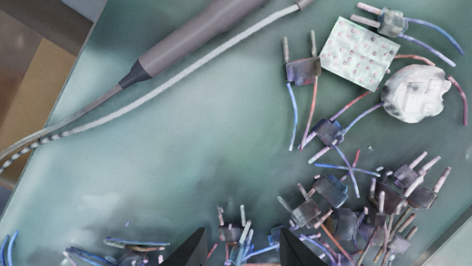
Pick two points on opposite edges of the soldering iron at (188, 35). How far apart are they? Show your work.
True size ≈ 1.5 cm
Endpoints: (181, 26), (197, 47)
Size in the image = √((197 − 181)² + (47 − 26)²) = 26 px
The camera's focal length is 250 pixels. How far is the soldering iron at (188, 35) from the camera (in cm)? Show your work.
Depth = focal length × true size / size in the image = 250 × 1.5 / 26 = 14.4 cm
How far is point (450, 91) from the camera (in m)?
0.194
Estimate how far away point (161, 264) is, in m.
0.073
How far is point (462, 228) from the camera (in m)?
0.225
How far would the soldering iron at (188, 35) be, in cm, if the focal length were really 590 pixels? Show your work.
Depth = focal length × true size / size in the image = 590 × 1.5 / 26 = 34.0 cm
